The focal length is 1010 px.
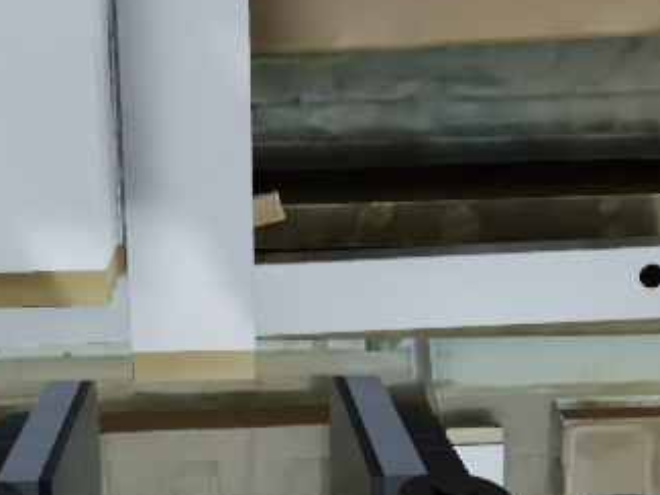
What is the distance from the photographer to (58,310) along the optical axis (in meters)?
0.309

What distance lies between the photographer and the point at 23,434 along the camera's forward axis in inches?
5.05

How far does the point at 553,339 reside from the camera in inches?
16.82

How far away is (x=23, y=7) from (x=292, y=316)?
18.3 centimetres

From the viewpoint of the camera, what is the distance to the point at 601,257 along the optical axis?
324 mm

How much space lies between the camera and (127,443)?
41.8 centimetres

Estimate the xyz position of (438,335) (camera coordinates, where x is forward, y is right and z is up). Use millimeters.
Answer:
(352, 36, -29)

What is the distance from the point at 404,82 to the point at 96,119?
228 mm

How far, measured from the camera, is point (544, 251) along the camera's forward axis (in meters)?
0.322

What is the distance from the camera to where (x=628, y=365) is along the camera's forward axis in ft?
1.421

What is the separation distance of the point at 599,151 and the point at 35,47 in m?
0.272

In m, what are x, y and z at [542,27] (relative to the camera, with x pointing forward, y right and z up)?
(0.223, 0.045, 0.047)

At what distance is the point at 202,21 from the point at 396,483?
0.087 metres

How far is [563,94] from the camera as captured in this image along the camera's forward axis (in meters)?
0.375

